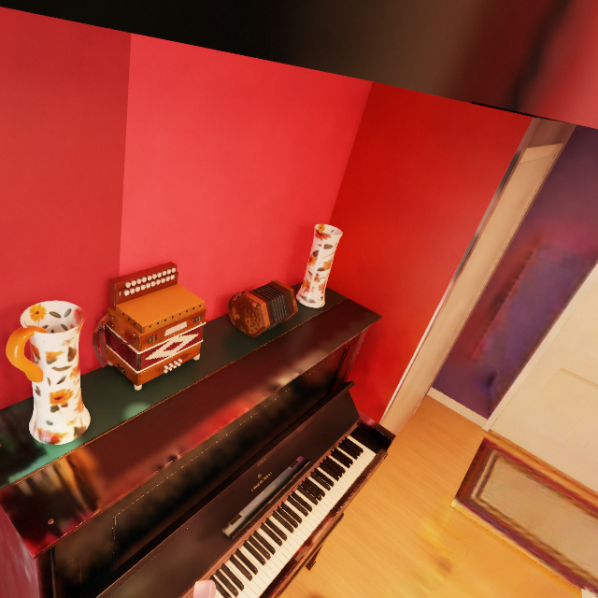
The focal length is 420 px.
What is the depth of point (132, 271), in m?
1.25
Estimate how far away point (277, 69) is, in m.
1.31
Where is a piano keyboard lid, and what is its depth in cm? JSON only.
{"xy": [214, 512], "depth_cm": 138.5}
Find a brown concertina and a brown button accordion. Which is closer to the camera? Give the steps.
Brown concertina: pixel (259, 308), depth: about 149.7 cm
Brown button accordion: pixel (142, 347), depth: about 115.7 cm
Depths: 115.7 < 149.7
Answer: brown button accordion
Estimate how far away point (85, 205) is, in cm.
103.3
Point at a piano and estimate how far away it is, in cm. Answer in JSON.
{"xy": [40, 513], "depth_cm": 88.6}
